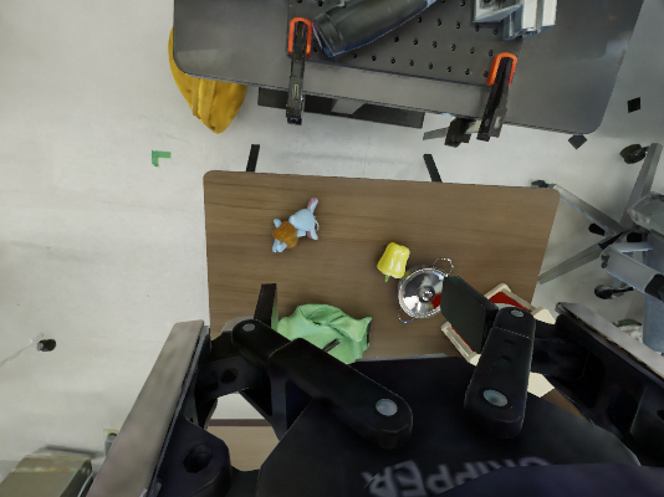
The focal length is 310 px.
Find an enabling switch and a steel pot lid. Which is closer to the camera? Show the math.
Enabling switch: at (358, 6), depth ≈ 34.0 cm
Steel pot lid: at (423, 305), depth ≈ 56.3 cm
Comparison: 34.0 < 56.3
Closer to the camera: enabling switch
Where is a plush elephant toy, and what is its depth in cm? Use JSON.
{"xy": [287, 231], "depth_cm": 51.7}
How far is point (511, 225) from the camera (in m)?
0.564
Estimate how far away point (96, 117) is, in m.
1.114
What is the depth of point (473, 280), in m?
0.591
